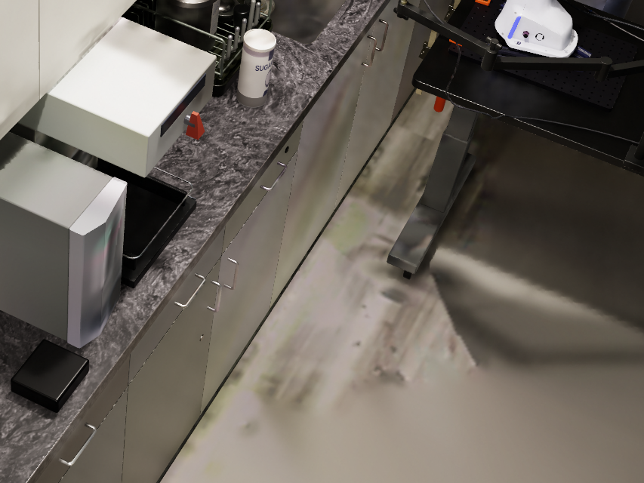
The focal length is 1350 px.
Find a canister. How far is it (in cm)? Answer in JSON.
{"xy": [250, 93], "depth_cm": 323.5}
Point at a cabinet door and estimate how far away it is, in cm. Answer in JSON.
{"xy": [337, 116], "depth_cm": 372.2}
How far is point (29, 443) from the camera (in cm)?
254.0
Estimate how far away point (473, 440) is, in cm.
371.0
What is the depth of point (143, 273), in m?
2.849
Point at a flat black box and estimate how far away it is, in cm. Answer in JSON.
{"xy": [44, 373], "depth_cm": 260.3}
